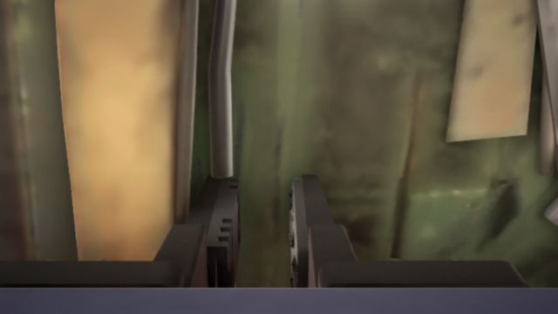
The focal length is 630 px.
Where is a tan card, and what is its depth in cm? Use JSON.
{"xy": [500, 28], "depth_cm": 13.7}
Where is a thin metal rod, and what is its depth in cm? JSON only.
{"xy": [218, 167], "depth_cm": 14.3}
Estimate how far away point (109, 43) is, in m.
0.11
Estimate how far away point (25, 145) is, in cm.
12.6
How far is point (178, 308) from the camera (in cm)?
6.4
